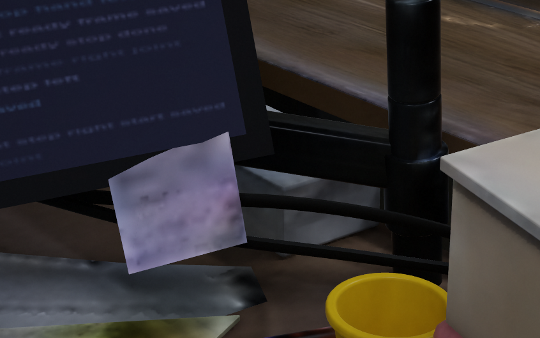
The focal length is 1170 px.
For pixel [489, 218] versus pixel [280, 139], closer to the camera is pixel [489, 218].
In this image, the depth of pixel [416, 308] is roughly 73.7 cm.
In the real scene, pixel [127, 326] and pixel [416, 308] are separated by 19.6 cm, point to point.
Relative to the camera, pixel [127, 326] sits at a depth of 79.0 cm.
